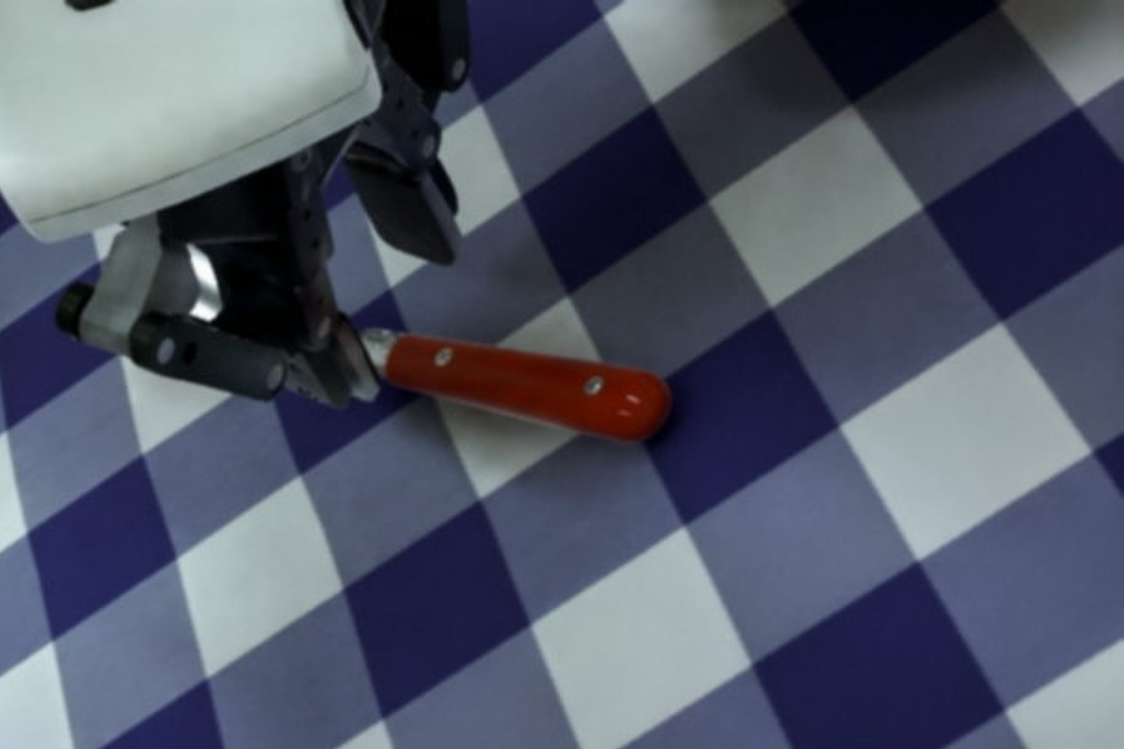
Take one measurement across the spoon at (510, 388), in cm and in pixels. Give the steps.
Physical span ≈ 1.6 cm
Edge pixels: (506, 415), (518, 350)
Apparent span = √((518 − 506)² + (415 − 350)²) = 66 px
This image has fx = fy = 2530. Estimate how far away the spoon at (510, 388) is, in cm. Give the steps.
Distance from the camera = focal length × physical span / apparent span = 2530 × 1.6 / 66 = 61.3 cm
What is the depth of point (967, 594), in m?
0.499
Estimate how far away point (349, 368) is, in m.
0.589
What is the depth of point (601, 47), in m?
0.667
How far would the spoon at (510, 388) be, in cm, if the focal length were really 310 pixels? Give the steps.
Distance from the camera = focal length × physical span / apparent span = 310 × 1.6 / 66 = 7.5 cm
